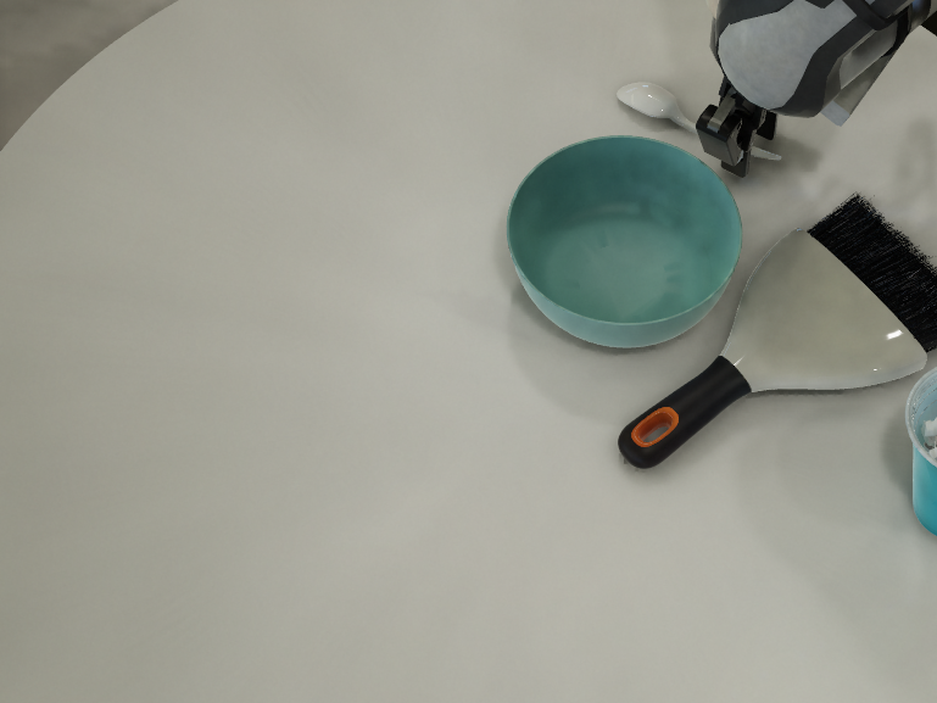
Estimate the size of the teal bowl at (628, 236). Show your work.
Actual size ≈ 17.1 cm
Opposite edges: (508, 241), (742, 241)
Size in the image = 742 - 508 = 234 px
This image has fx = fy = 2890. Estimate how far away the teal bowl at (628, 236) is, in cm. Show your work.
Distance from the camera = focal length · actual size / size in the image = 2890 · 17.1 / 234 = 211.2 cm
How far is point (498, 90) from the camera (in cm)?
224.2
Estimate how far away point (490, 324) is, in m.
2.127
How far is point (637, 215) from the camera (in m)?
2.177
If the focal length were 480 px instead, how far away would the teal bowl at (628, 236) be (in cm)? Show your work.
Distance from the camera = focal length · actual size / size in the image = 480 · 17.1 / 234 = 35.1 cm
